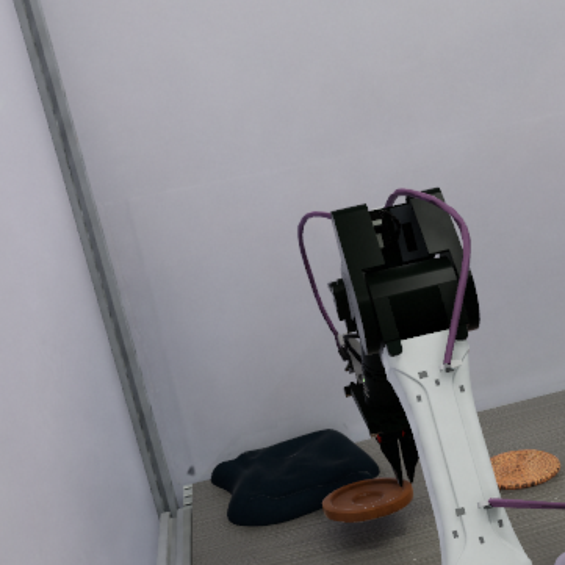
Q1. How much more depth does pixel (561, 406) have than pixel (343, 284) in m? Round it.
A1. 0.36 metres

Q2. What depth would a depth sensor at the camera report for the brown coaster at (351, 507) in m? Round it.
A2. 1.05 metres

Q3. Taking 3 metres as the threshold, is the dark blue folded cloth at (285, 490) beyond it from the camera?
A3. No

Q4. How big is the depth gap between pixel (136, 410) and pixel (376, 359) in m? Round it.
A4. 0.35 metres

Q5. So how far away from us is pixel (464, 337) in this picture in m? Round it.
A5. 0.68 metres

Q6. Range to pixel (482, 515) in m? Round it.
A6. 0.64 metres

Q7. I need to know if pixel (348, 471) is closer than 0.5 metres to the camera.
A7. No

